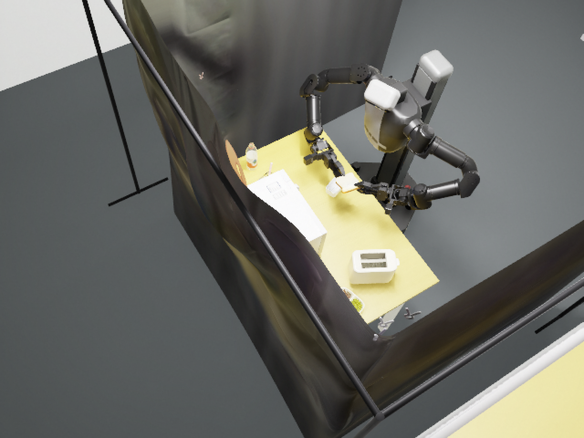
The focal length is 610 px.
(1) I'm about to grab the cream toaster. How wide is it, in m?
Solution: About 0.25m.
